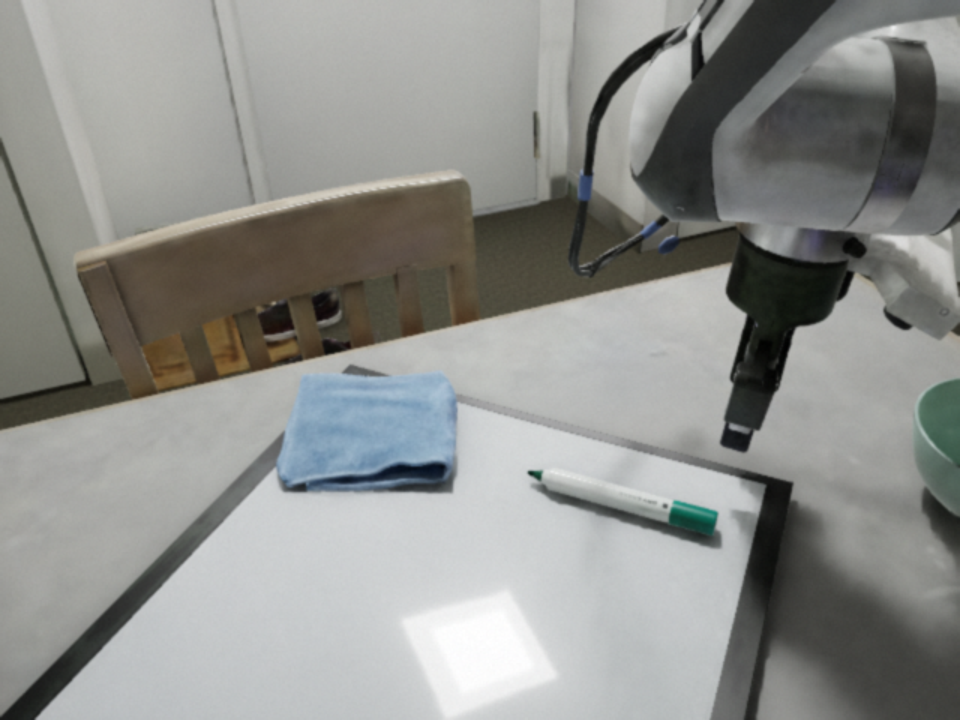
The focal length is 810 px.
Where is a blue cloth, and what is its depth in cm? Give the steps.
Position in the image: (416, 435)
Opposite edges: (285, 433), (455, 429)
Apparent size = √((455 - 285)² + (433 - 429)²) = 170 px
Physical size ≈ 15.3 cm
Distance = focal length × physical size / apparent size = 810 × 15.3 / 170 = 72.9 cm
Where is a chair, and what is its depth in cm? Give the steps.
Position in the image: (170, 278)
Opposite edges: (97, 324), (473, 238)
Apparent size = √((473 - 97)² + (324 - 238)²) = 386 px
Physical size ≈ 41.6 cm
Distance = focal length × physical size / apparent size = 810 × 41.6 / 386 = 87.3 cm
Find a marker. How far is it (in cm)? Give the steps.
Position in the image: (596, 492)
Opposite edges: (528, 471), (670, 511)
Apparent size = √((670 - 528)² + (511 - 471)²) = 148 px
Physical size ≈ 11.9 cm
Distance = focal length × physical size / apparent size = 810 × 11.9 / 148 = 65.1 cm
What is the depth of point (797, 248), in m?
0.510
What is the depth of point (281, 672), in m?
0.535
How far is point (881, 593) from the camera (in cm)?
59.5
